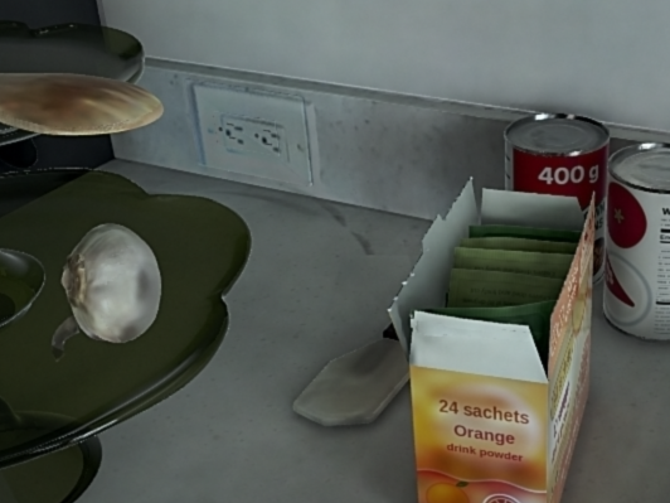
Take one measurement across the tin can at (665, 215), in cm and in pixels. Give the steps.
Actual span ~ 13.5 cm
Edges: (661, 342), (668, 142)
Apparent span = sqrt((668 - 661)**2 + (342 - 142)**2) = 200 px
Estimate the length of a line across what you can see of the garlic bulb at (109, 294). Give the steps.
Actual span ~ 5.5 cm
Edges: (103, 340), (119, 225)
Apparent span = sqrt((119 - 103)**2 + (340 - 225)**2) = 116 px
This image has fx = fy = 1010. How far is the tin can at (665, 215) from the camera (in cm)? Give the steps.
Distance = focal length * actual span / apparent span = 1010 * 13.5 / 200 = 68.2 cm
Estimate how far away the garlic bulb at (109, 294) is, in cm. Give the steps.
Distance = focal length * actual span / apparent span = 1010 * 5.5 / 116 = 47.9 cm
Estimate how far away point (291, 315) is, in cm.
71.2
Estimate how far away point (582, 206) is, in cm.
70.0
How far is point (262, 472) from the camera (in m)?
0.567
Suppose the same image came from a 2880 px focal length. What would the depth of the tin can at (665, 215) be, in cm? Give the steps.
Distance = focal length * actual span / apparent span = 2880 * 13.5 / 200 = 194.4 cm
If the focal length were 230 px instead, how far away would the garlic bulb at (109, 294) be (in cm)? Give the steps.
Distance = focal length * actual span / apparent span = 230 * 5.5 / 116 = 10.9 cm
